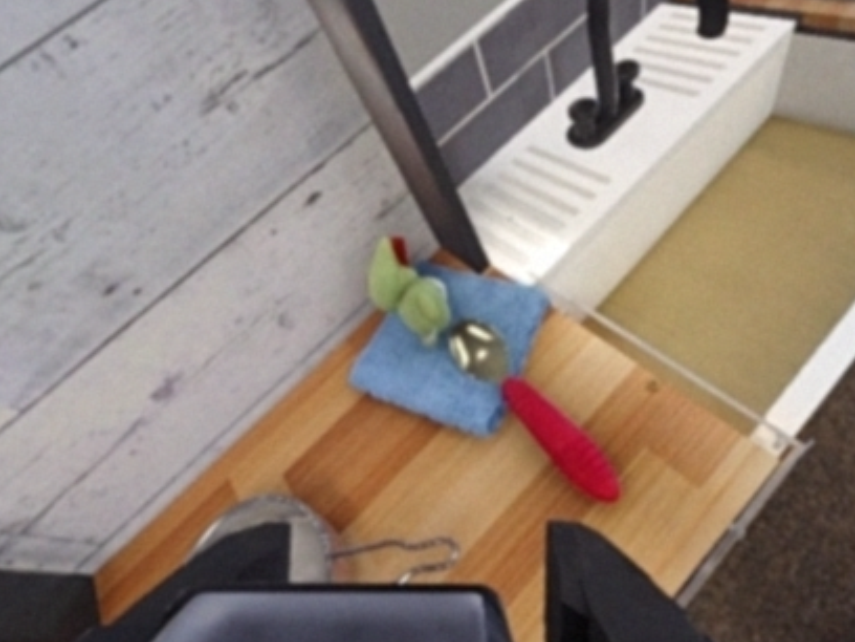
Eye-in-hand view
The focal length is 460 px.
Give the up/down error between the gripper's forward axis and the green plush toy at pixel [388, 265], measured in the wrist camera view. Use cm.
7.5 cm up

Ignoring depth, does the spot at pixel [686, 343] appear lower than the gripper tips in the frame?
no

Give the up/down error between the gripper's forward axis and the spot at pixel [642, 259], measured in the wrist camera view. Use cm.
8.7 cm up

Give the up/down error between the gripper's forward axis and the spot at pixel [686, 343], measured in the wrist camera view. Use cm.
1.8 cm up

